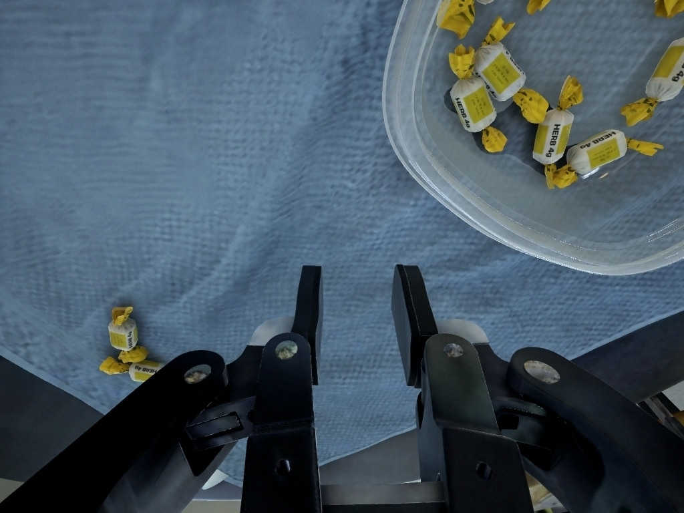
The distance between the lens and the wrapped candy at x=559, y=128 is 0.164 metres.
Going straight from the spot at pixel x=540, y=501 to the wrapped candy at x=559, y=128 covers 0.452 metres.
Depth comparison of the spot at pixel x=540, y=501 and the spot at pixel x=597, y=151: the farther is the spot at pixel x=540, y=501.
Measured from the camera, the spot at pixel x=594, y=429 is 0.065 metres away.
Of the spot at pixel x=309, y=163 and the spot at pixel x=222, y=334, the one farther from the camera is the spot at pixel x=222, y=334.
The Euclidean distance from the spot at pixel x=222, y=334 to the spot at pixel x=568, y=125 measures 0.243 metres.
Given the spot at pixel x=161, y=175 and the spot at pixel x=568, y=125, the farther one from the lens is the spot at pixel x=161, y=175.
